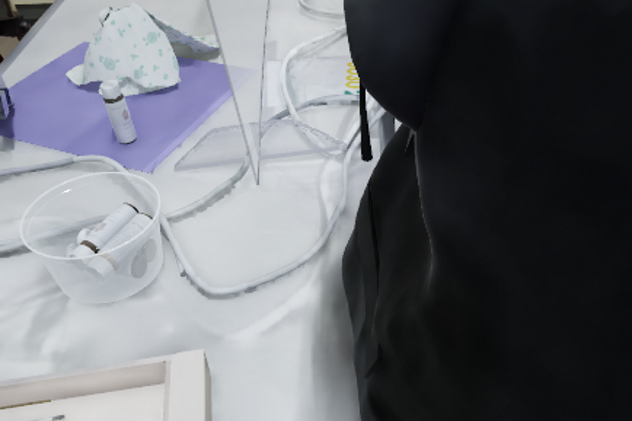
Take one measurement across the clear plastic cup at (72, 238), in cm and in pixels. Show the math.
True size ≈ 11.6 cm
Opposite edges: (23, 241), (160, 234)
Size in pixels = √((160 - 23)² + (241 - 234)²) = 137 px
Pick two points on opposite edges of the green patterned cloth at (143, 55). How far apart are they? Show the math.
True size ≈ 10.8 cm
Opposite edges: (128, 94), (159, 18)
Size in pixels = √((159 - 128)² + (94 - 18)²) = 82 px
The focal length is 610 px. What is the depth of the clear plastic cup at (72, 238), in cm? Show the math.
Distance = focal length × true size / size in pixels = 610 × 11.6 / 137 = 51.6 cm
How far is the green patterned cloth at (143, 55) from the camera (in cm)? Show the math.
Distance = focal length × true size / size in pixels = 610 × 10.8 / 82 = 80.3 cm
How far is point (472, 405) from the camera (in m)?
0.319
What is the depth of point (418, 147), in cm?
24.4
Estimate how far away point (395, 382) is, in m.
0.376
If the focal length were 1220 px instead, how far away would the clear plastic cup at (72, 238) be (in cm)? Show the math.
Distance = focal length × true size / size in pixels = 1220 × 11.6 / 137 = 103.3 cm
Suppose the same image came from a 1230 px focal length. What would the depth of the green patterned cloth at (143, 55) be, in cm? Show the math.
Distance = focal length × true size / size in pixels = 1230 × 10.8 / 82 = 162.0 cm
